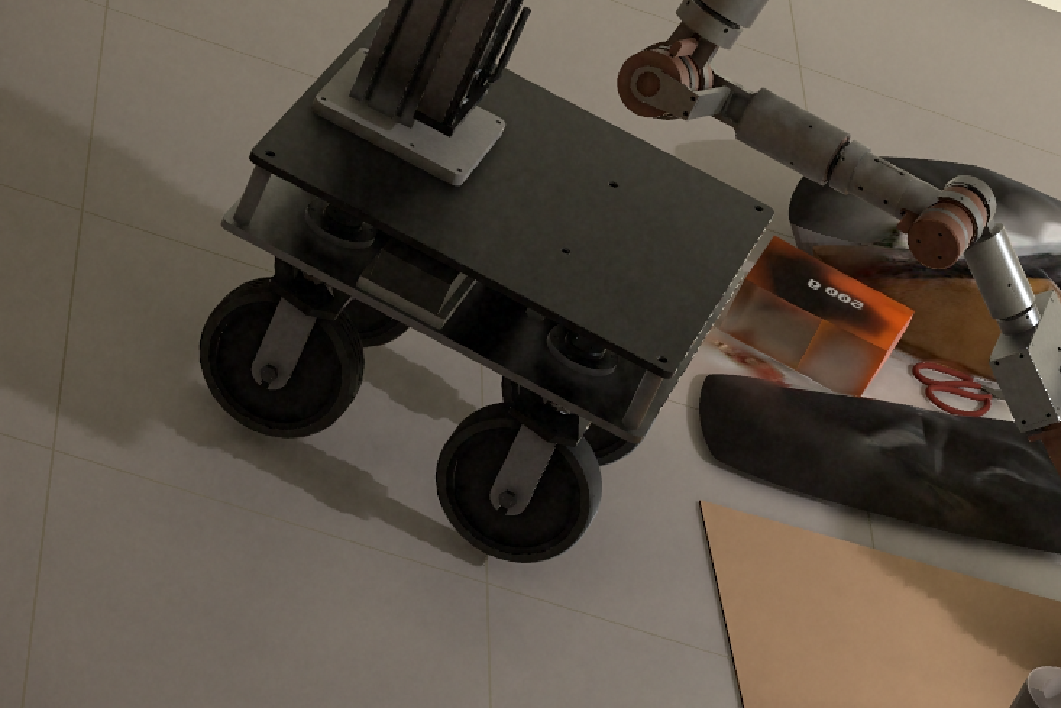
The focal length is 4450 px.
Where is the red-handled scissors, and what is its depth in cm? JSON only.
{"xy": [985, 409], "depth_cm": 584.7}
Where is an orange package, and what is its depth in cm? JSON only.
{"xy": [775, 317], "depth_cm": 571.8}
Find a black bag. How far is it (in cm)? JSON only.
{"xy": [911, 479], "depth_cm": 557.8}
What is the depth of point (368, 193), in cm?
486.4
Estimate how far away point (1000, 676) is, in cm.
532.7
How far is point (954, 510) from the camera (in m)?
5.57
